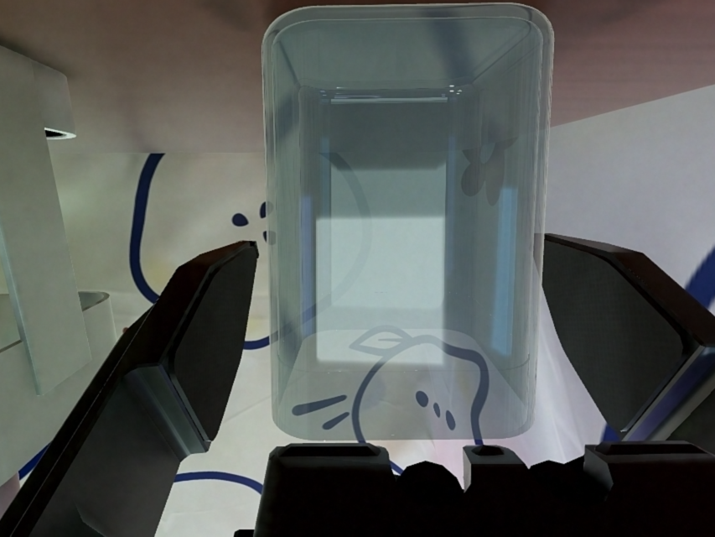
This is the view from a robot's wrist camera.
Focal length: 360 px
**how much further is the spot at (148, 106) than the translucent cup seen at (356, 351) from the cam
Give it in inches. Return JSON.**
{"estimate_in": 3.2}

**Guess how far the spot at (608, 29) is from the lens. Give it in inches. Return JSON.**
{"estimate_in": 3.6}

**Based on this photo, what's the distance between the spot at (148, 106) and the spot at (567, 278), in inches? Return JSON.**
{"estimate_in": 7.3}

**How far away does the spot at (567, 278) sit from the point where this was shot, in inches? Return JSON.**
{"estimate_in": 3.5}

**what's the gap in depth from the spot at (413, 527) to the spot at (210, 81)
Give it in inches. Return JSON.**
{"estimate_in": 4.3}

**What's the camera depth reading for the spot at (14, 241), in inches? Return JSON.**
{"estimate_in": 3.8}

